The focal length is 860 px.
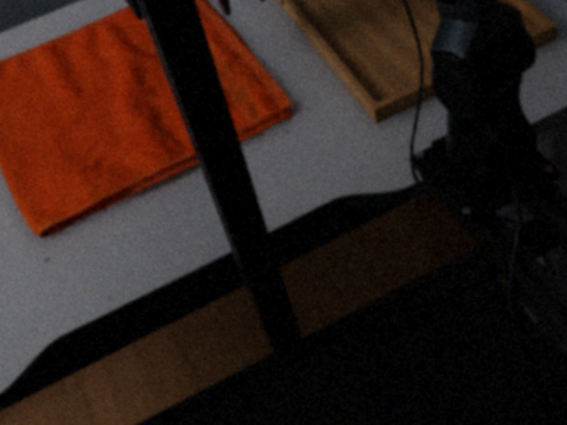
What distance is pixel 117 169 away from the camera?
42.16 inches

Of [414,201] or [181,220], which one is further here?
[414,201]

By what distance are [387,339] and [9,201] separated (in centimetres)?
51.4

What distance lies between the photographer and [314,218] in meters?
1.003

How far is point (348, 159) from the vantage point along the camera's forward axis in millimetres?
1030

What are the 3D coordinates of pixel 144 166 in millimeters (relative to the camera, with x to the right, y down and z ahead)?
(-168, -57, 1062)

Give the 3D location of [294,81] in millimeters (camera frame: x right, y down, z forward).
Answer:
(15, -172, 1131)

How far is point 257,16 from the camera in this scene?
1.231 meters

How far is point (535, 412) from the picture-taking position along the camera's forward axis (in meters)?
0.776

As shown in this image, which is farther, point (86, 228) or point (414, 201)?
point (414, 201)

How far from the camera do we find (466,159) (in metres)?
0.879

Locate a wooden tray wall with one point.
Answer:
(313,36)

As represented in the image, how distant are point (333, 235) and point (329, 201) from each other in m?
0.065

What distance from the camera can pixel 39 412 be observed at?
5.799 ft

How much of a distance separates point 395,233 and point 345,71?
0.838 meters

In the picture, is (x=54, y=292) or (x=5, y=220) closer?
(x=54, y=292)

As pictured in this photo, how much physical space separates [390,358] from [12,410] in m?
1.168

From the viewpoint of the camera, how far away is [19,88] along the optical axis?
1201 millimetres
